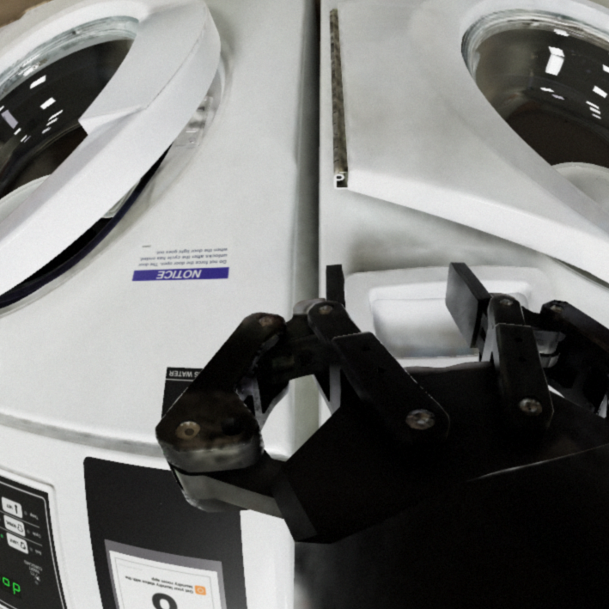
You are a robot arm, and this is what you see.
Query: Assess if pixel x=458, y=272 is at a larger distance from the camera than pixel x=557, y=10. Yes or no?
Result: no
Query: which of pixel x=231, y=599 and pixel x=337, y=39 does the camera see from farther away
Reply in plain English.
Result: Pixel x=337, y=39 is more distant.
Query: Quick one: depth of pixel x=470, y=427? Reply in plain English.
Result: That's 0.078 m.
Query: Estimate depth: pixel x=354, y=40. Reply in plain English.
Result: I'd estimate 0.300 m.
Query: Report the point-to-point distance between pixel x=557, y=10 and pixel x=337, y=39. Reply in plain English.
Result: 0.355 m or so.
Query: Could you check if pixel x=386, y=411 is closer to the camera than 0.15 m? Yes or no?
Result: yes
Query: how far away is pixel x=354, y=40 from pixel x=231, y=599
Reply in plain English.
Result: They're about 0.448 m apart.
